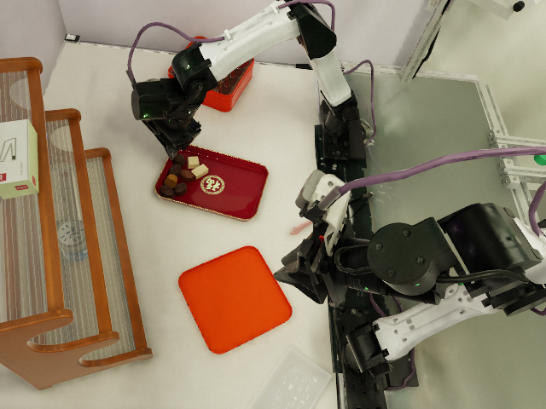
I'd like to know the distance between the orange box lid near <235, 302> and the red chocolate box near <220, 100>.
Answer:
53.9 cm
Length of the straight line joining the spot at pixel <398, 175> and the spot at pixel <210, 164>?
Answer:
79.4 cm
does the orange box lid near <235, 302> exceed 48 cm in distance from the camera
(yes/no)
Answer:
yes
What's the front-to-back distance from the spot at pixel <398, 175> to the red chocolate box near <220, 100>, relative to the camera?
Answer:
82.0 cm
